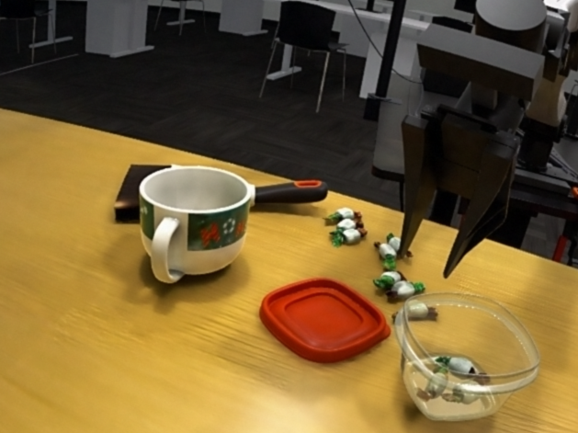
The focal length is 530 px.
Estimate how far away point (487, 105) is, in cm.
40.5
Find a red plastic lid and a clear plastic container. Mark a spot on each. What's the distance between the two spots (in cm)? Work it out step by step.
Red plastic lid: at (326, 310), depth ≈ 54.1 cm
Clear plastic container: at (455, 331), depth ≈ 49.4 cm
Gap across the image ≈ 12.5 cm
Depth gap = 54.1 - 49.4 = 4.7 cm
Total distance = √(gap across the image² + depth gap²) = √(12.5² + 4.7²) = 13.4 cm
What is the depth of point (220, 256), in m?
0.536
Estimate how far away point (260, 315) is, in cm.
51.8
